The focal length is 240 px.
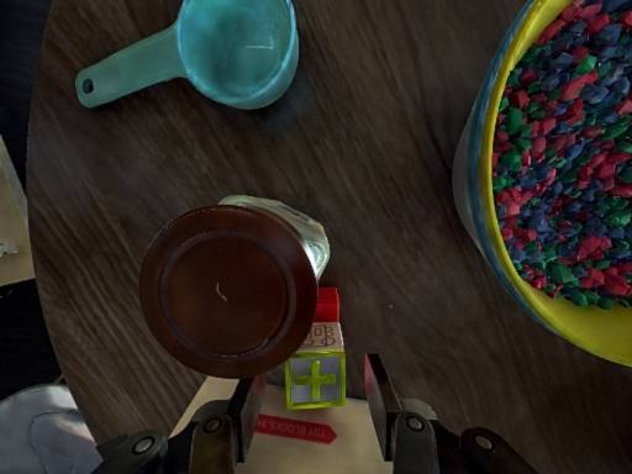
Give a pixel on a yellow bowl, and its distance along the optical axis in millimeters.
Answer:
(614, 335), 106 millimeters

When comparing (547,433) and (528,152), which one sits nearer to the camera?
(528,152)

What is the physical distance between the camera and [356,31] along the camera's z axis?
14.8 centimetres

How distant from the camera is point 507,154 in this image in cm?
10.7

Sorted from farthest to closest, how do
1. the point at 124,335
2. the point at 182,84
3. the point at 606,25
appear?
the point at 124,335
the point at 182,84
the point at 606,25

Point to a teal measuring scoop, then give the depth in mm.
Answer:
(226, 47), 144 mm

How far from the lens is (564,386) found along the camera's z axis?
0.179 m

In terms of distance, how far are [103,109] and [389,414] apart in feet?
0.754

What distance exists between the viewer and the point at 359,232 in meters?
0.164

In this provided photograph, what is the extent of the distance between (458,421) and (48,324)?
31.2 centimetres

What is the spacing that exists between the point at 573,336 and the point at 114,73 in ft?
0.844

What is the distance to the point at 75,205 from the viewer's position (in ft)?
0.531

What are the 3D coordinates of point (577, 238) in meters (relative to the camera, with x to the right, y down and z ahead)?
(0.143, 0.001, 0.131)

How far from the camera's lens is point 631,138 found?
4.77 inches

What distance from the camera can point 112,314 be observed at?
172 mm

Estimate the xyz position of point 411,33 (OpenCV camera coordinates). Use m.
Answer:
(0.059, -0.126, 0.148)

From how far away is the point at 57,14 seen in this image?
0.483ft

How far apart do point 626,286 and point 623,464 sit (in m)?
0.190

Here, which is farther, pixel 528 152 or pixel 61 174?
pixel 61 174
